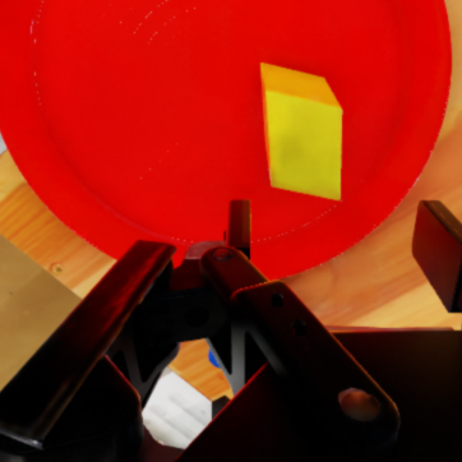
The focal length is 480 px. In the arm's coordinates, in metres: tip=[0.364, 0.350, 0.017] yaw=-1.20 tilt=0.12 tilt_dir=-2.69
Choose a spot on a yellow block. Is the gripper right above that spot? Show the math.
Yellow block: at (296, 133)
Where the gripper would land: (322, 194)
Offset right in the image ≈ -0.011 m
Offset up in the image ≈ 0.026 m
Image right, in the arm's axes = (cos(yaw), sin(yaw)) = (cos(-1.20), sin(-1.20)) = (0.362, -0.932)
Image up, in the arm's axes = (-sin(yaw), cos(yaw)) = (0.932, 0.362)
Move = offset right * image right + offset up * image up = -0.011 * (0.362, -0.932) + 0.026 * (0.932, 0.362) = (0.020, 0.020) m
Goal = tip + move = (0.364, 0.350) + (0.020, 0.020) = (0.384, 0.370) m
Length of the move = sqrt(0.020^2 + 0.020^2) = 0.028 m
Lined up (within 0.02 m)? 0.028 >= 0.02, so no
